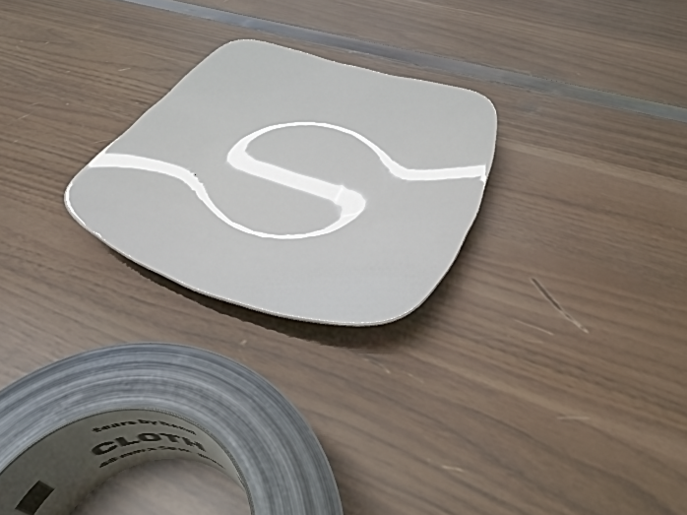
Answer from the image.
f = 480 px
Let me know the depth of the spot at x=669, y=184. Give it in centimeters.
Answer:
31.4 cm
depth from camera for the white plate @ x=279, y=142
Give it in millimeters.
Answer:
319 mm
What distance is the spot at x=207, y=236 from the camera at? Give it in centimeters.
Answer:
25.7 cm
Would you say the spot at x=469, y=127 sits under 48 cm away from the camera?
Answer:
yep
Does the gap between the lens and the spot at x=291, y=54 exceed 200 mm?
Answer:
yep
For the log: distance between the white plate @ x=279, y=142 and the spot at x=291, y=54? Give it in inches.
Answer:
3.2 in
